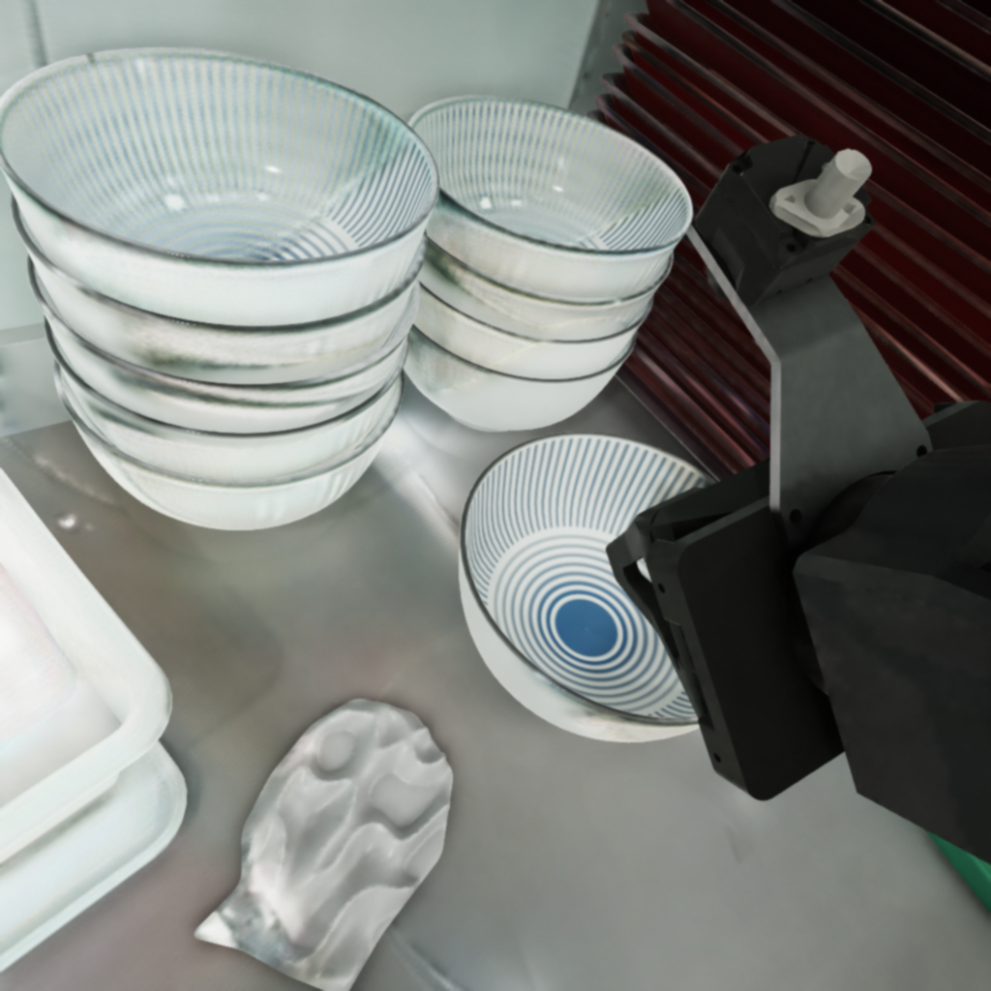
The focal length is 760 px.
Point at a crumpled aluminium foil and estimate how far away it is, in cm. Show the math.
Location: (313, 898)
Endpoints: (255, 802), (422, 880)
Apparent size = sqrt((422 - 255)^2 + (880 - 802)^2) = 184 px
Real size ≈ 7.6 cm
Distance = focal length * real size / apparent size = 760 * 7.6 / 184 = 31.4 cm
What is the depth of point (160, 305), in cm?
25.5
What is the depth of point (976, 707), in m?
0.12
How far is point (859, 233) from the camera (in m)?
0.16
